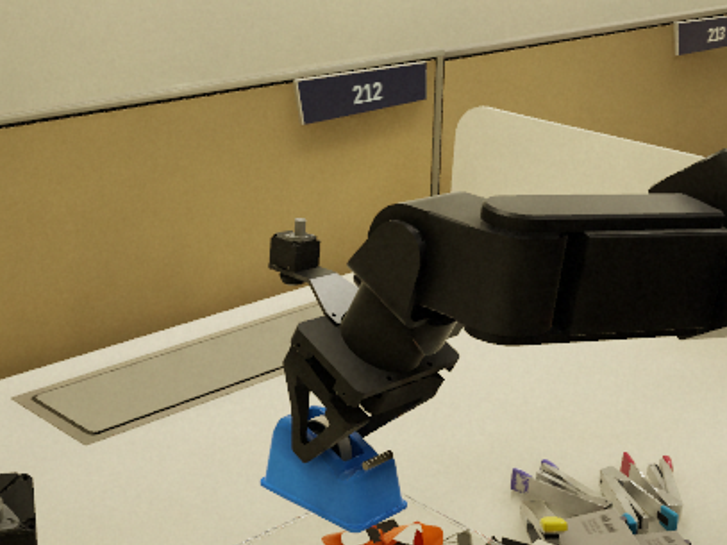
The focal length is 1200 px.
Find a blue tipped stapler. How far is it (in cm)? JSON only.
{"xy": [633, 503], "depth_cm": 99.1}
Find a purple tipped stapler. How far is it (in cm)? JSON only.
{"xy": [568, 492], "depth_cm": 100.0}
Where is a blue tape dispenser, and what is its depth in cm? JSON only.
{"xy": [333, 490], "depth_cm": 79.9}
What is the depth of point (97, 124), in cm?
127.7
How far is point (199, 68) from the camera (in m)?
1.511
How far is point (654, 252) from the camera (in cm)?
68.6
